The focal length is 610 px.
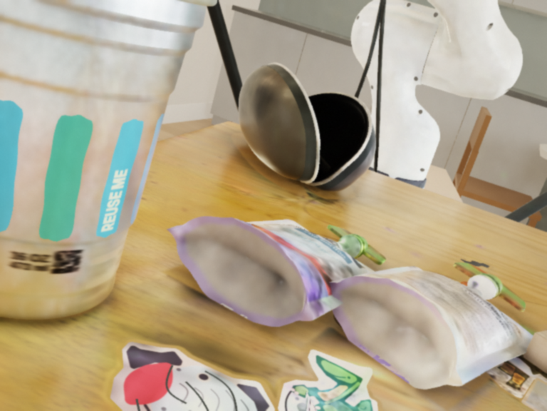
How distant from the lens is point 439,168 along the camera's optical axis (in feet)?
6.56

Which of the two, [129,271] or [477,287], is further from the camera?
[477,287]

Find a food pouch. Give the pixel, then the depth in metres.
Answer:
(469, 340), 0.255 metres

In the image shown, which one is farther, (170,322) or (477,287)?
(477,287)

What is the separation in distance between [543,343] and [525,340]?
19 millimetres

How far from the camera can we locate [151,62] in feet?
0.64

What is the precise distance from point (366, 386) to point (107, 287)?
0.11 m

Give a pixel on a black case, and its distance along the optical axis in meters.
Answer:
(295, 127), 0.439 meters

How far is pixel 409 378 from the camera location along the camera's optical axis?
252 mm

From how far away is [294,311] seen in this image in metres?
0.26

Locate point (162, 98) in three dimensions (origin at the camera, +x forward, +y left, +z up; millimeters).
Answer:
(214, 39, 37)

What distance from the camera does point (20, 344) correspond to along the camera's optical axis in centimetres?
20.6

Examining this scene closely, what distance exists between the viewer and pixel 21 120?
186mm

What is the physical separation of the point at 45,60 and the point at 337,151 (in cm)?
38.0

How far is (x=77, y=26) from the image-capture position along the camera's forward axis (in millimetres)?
175

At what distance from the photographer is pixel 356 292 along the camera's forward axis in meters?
0.27

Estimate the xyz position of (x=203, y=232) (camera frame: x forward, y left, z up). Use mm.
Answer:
(274, 32, -12)

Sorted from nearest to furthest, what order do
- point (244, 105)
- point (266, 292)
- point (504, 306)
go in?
1. point (266, 292)
2. point (504, 306)
3. point (244, 105)

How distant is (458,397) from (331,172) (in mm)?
231
